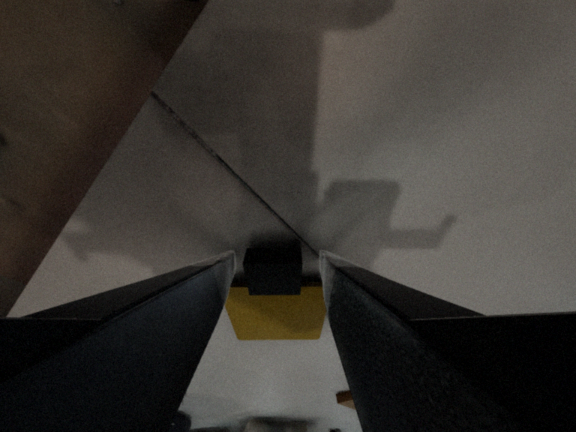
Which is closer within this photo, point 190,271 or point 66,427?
point 66,427

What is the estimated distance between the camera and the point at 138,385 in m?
0.035

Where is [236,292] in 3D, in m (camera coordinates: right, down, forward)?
(-0.027, 0.041, 0.093)

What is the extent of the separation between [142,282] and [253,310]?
7.2 cm

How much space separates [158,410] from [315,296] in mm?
71

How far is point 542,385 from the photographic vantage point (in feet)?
0.049

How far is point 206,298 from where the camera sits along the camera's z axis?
0.190 ft

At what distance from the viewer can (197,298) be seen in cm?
5.3

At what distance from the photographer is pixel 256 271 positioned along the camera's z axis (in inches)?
3.05

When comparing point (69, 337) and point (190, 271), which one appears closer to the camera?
point (69, 337)

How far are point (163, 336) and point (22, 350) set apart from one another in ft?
0.077

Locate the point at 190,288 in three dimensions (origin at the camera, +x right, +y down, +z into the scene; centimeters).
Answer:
(-2.8, 2.1, 5.0)

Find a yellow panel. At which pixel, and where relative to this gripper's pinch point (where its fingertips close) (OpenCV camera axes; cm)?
[266,309], offset (-0.7, 3.1, 1.5)

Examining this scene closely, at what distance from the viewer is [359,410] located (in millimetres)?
45

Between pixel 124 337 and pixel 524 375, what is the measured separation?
0.055 metres

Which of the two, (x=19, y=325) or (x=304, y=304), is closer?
(x=19, y=325)

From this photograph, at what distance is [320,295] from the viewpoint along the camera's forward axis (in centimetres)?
9.5

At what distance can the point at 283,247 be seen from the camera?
83 millimetres
